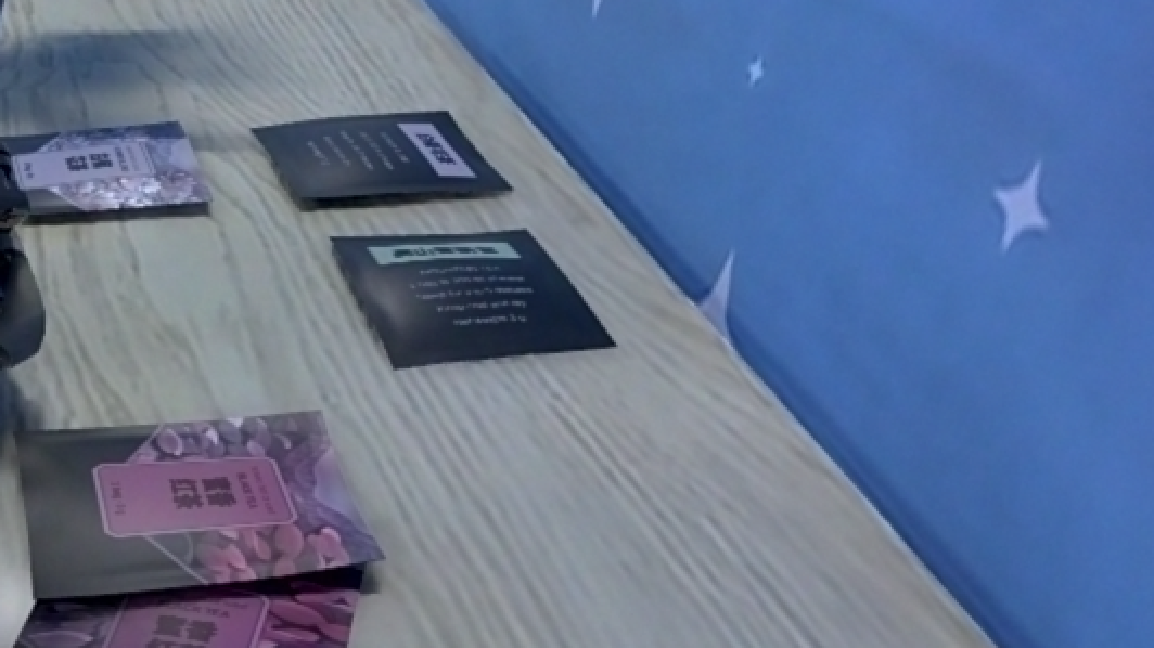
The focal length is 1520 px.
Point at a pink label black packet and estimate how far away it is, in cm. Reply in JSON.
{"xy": [231, 469], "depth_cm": 42.8}
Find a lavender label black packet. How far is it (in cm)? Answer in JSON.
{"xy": [85, 159], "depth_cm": 59.0}
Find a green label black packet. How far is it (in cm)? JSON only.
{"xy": [421, 284], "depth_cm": 52.9}
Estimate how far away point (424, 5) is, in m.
0.787
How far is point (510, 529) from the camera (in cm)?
43.1
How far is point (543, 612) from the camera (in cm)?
40.3
